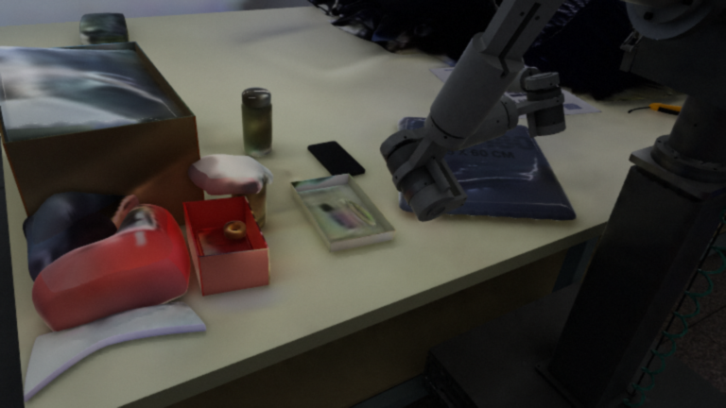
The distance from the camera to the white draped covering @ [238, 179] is 97.0 cm.
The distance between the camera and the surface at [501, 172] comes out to 128.2 cm.
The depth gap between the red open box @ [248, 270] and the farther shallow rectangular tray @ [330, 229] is 18.2 cm.
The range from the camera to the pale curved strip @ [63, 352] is 76.7 cm.
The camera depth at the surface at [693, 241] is 95.7 cm.
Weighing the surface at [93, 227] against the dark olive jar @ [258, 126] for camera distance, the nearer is the surface at [93, 227].
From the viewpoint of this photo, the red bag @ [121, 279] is 82.2 cm away.
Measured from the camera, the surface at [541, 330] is 141.5 cm away.
